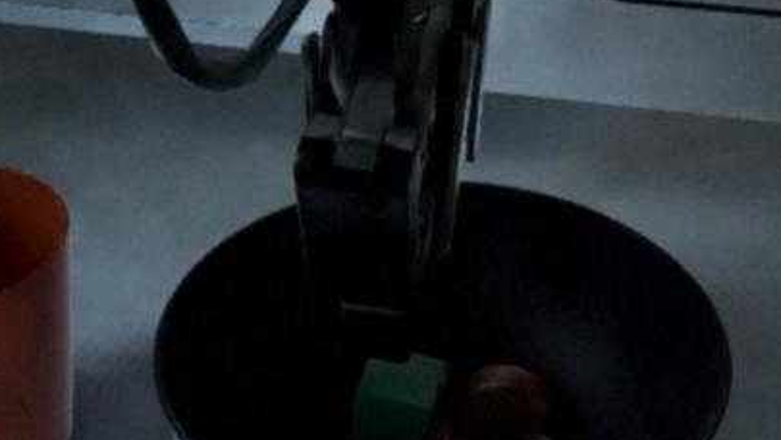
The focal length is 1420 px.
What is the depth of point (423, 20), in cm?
33.7
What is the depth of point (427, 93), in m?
0.359
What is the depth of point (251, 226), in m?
0.460
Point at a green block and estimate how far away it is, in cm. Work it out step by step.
Pixel: (409, 396)
Edge pixels: (356, 394), (435, 413)
Apparent size = √((435 - 356)² + (413 - 394)²) = 81 px
True size ≈ 2.6 cm
Distance from the camera = focal length · true size / apparent size = 1420 · 2.6 / 81 = 45.6 cm
